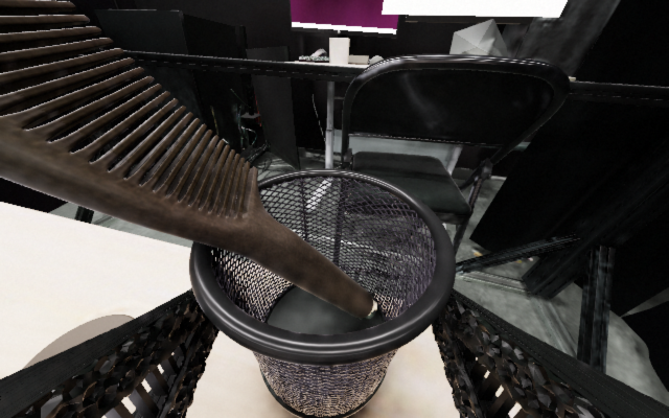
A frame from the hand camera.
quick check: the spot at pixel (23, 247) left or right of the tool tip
left
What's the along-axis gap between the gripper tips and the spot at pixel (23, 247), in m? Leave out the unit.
0.083
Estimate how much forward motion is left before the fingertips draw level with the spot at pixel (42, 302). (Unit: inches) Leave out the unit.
1.3
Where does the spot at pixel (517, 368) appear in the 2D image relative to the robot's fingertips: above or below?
below
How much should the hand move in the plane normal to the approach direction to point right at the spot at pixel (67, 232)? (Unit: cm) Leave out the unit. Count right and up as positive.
-26.0, -3.4
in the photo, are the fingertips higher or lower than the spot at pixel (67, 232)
lower
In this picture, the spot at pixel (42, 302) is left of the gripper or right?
left
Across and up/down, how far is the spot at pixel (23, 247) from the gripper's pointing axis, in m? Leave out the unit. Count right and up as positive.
-0.278, -0.038
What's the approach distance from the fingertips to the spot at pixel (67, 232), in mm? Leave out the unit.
102
